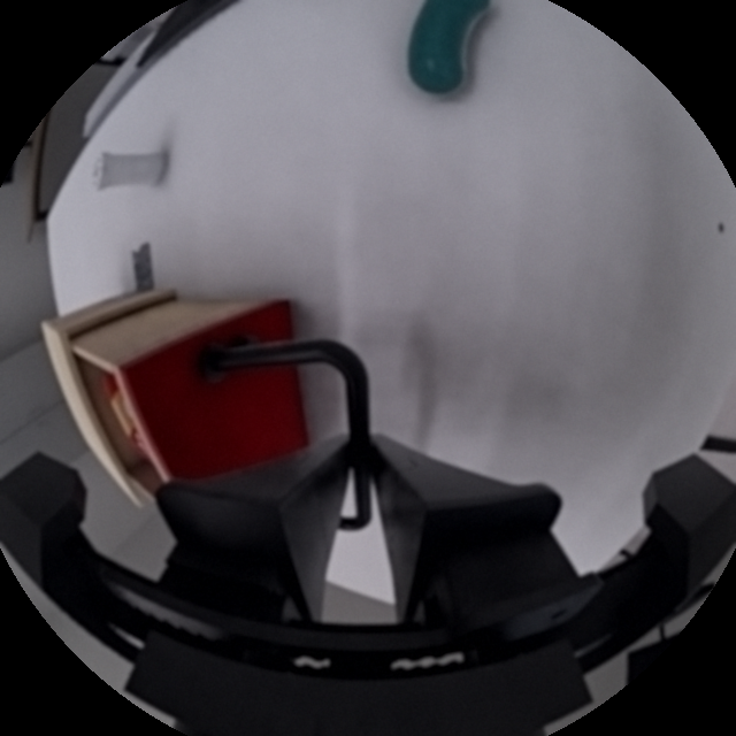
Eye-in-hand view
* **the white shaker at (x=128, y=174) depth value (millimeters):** 113
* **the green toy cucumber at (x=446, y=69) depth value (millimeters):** 57
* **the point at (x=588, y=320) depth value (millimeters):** 94
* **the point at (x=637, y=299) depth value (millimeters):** 80
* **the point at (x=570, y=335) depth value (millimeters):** 100
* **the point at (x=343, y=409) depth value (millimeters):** 162
